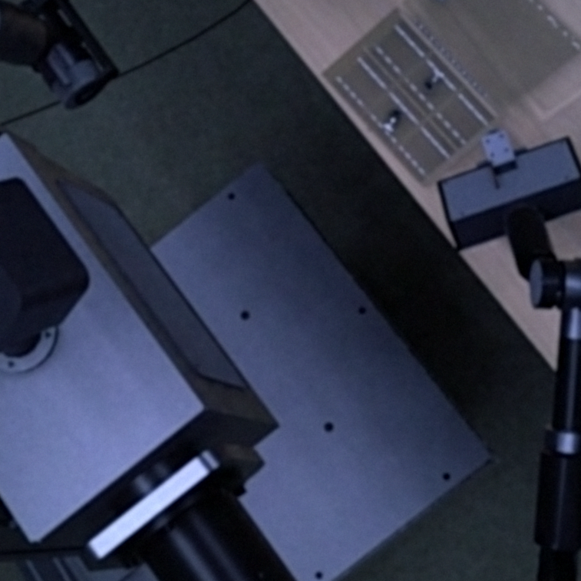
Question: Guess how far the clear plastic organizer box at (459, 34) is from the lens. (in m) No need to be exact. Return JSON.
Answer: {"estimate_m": 1.8}

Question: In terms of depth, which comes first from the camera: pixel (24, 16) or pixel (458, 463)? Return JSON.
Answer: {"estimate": "pixel (24, 16)"}

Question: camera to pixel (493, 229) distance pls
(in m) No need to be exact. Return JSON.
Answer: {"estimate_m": 1.7}

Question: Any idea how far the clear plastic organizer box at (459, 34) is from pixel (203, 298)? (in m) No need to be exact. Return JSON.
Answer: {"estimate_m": 0.5}

